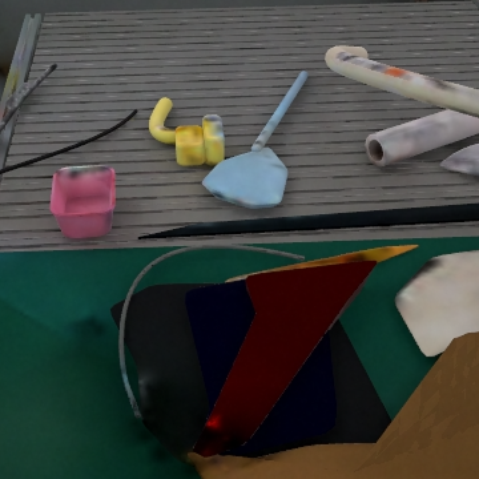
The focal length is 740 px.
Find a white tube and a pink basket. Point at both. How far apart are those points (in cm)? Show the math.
White tube: at (431, 129), depth ≈ 103.4 cm
Pink basket: at (80, 205), depth ≈ 95.8 cm
Offset across the image ≈ 49.2 cm
Depth offset = 103.4 - 95.8 = 7.6 cm
Straight-line distance = √(offset across the image² + depth offset²) = √(49.2² + 7.6²) = 49.8 cm
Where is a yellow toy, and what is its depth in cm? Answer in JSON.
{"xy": [188, 139], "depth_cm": 102.6}
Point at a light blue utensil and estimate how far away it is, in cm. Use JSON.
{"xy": [242, 184], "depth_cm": 96.1}
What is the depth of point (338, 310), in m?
0.772
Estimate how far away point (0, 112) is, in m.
1.163
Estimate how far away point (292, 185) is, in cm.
100.1
